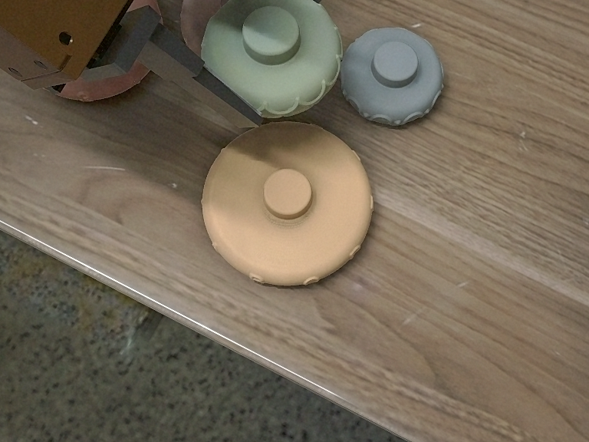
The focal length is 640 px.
how far away is the blue gray ring @ column 401, row 71 from the camera in this shot
I need it in centimetres. Round it.
Answer: 36
More than 70 cm between the camera and point column 294, row 89? True or false?
Answer: False.
Identify whichever of point column 278, row 441 and point column 416, row 391 lies farther from the camera.
Answer: point column 278, row 441
Depth of point column 202, row 417 minus depth of point column 11, row 218 (centimetres)? Round it.
Answer: 80
How far does the camera sit from point column 399, row 2 (centimetres)? Round it.
Answer: 40
Distance of point column 333, row 154 from camera < 30 cm? True or false?
Answer: False.
Determine the distance from the blue gray ring @ column 401, row 71 to point column 202, row 417. I need it in centimetres. Round it.
Answer: 94
